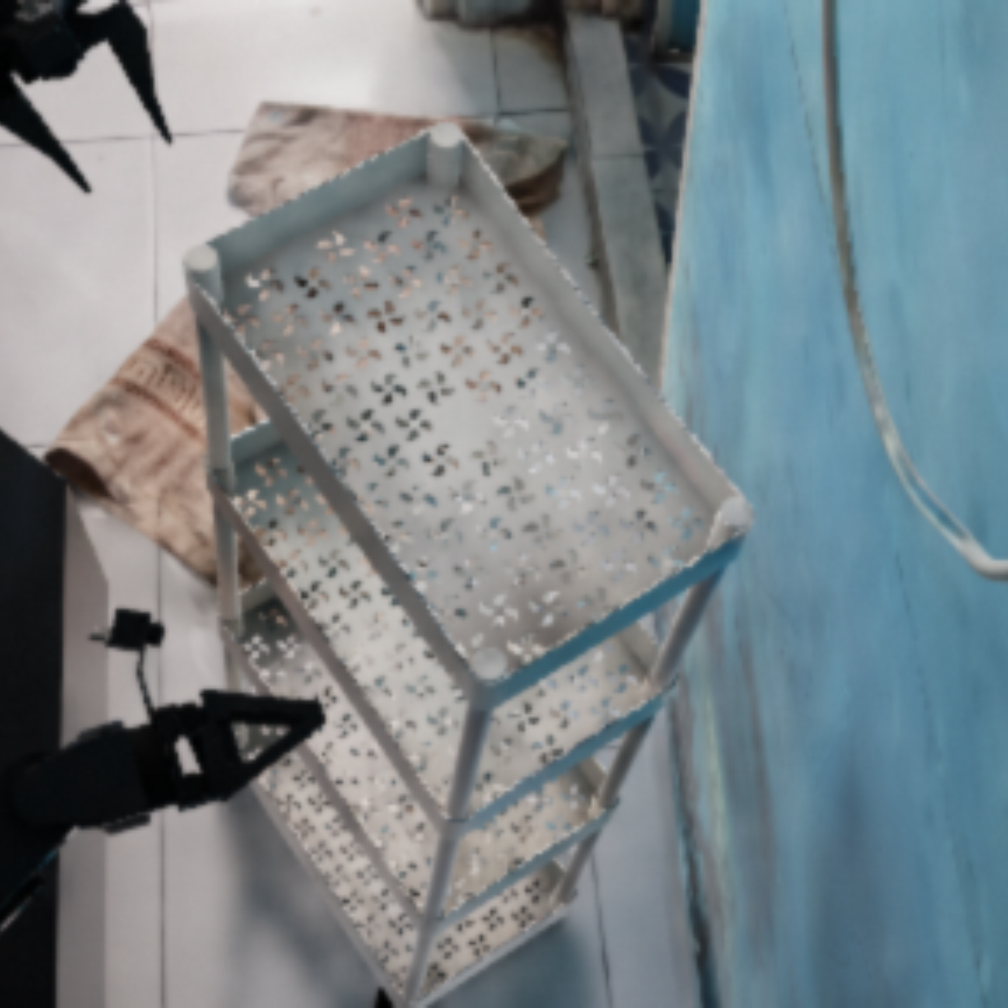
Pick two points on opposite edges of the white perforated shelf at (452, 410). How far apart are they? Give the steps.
True size: about 19.5 cm
Edges: (326, 499), (594, 311)
Size in pixels = sqrt((594 - 326)^2 + (499 - 311)^2) = 327 px
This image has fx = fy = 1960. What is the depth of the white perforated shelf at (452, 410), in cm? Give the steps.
Distance = focal length * true size / size in pixels = 1960 * 19.5 / 327 = 116.9 cm
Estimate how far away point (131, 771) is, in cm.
124.5
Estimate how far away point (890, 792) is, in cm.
100.0
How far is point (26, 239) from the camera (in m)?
2.16
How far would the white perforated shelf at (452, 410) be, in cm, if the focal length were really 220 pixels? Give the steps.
Distance = focal length * true size / size in pixels = 220 * 19.5 / 327 = 13.1 cm
